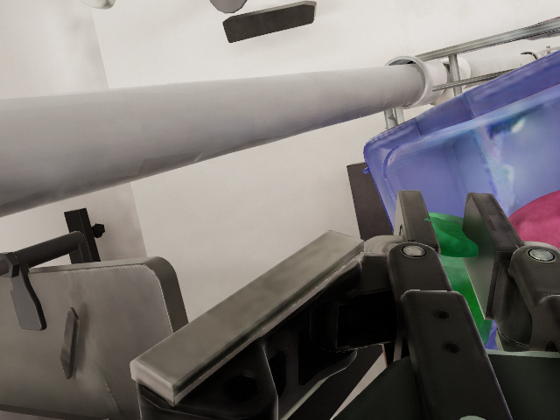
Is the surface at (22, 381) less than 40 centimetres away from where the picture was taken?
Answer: no
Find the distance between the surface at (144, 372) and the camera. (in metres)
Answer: roughly 0.087 metres
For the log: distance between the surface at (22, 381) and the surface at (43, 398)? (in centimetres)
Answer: roughly 3.6 centimetres
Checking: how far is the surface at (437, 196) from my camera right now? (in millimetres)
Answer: roughly 320 millimetres
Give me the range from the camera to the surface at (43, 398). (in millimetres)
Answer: roughly 597 millimetres
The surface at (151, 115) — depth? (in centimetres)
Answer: roughly 14.1 centimetres
